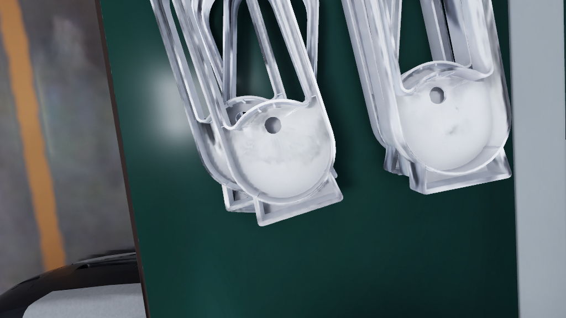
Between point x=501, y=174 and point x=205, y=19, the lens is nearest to point x=501, y=174.
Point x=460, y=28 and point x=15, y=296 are 93.5 cm apart.
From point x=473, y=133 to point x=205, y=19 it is 19.2 cm.
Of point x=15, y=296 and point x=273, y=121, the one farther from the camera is point x=15, y=296.
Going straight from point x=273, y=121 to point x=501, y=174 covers 13.5 cm.
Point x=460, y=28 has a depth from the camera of 20.2 cm.
